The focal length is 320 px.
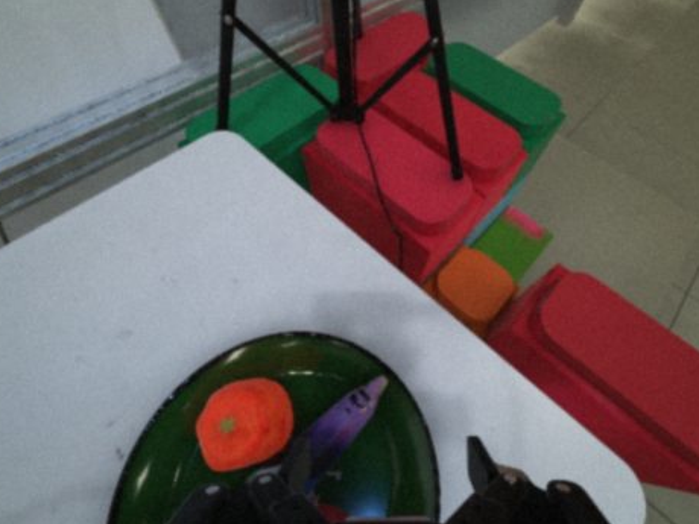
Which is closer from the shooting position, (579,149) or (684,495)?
(684,495)

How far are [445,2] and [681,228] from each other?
1.074 m

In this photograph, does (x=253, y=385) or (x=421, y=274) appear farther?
(x=421, y=274)

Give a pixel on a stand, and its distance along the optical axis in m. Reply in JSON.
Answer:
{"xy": [344, 111], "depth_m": 0.538}

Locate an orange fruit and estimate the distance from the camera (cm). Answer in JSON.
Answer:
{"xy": [251, 412], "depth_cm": 23.2}

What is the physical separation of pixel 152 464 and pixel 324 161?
18.18 inches

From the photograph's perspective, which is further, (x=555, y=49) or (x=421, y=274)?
(x=555, y=49)

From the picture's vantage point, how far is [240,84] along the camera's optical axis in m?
0.614

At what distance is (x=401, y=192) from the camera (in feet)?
1.617

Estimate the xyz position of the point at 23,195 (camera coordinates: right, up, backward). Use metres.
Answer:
(-0.457, 0.095, -0.532)

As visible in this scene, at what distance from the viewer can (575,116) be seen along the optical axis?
1.204m

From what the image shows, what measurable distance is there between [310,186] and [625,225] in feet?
3.442

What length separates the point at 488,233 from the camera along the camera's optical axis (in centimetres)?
83.3

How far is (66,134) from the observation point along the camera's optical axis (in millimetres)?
525

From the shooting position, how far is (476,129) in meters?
0.548

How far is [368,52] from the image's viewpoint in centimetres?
65.9

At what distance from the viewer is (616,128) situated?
3.822 ft

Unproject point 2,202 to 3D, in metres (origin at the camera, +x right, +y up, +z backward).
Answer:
(-0.466, 0.080, -0.514)

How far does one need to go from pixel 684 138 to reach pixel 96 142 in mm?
1867
